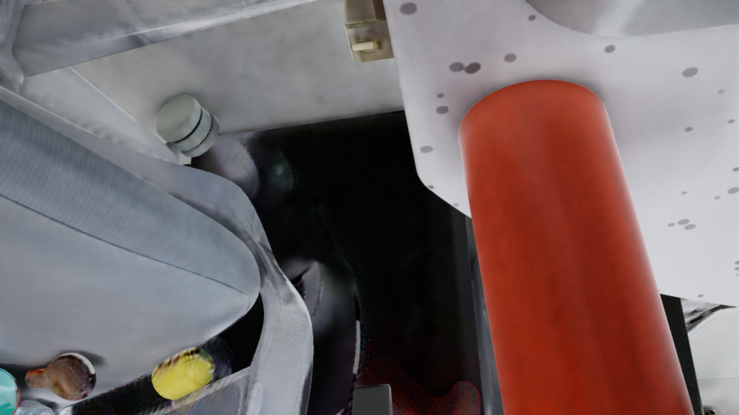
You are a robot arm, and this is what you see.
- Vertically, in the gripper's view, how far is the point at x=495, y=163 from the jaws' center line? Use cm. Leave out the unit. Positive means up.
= +4.4
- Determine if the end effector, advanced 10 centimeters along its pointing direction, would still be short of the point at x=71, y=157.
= yes
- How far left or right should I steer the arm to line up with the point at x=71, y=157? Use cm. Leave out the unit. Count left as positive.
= +20.4
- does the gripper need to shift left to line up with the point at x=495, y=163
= yes
